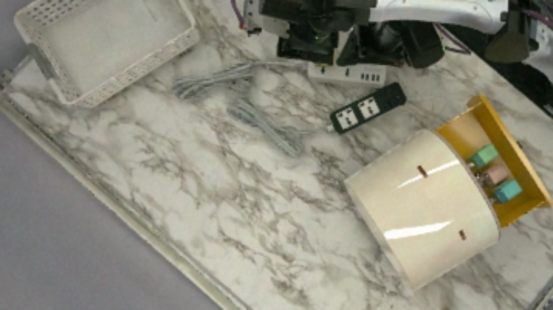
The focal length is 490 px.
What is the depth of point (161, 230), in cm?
97.8
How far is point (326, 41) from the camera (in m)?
0.81
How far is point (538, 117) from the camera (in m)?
1.02
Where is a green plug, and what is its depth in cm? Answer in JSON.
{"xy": [477, 160], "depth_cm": 86.9}
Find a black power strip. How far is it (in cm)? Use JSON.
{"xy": [386, 101], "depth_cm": 98.3}
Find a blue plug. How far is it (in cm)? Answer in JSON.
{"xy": [511, 185], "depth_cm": 86.7}
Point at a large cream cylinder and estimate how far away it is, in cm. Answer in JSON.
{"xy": [409, 180], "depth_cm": 75.9}
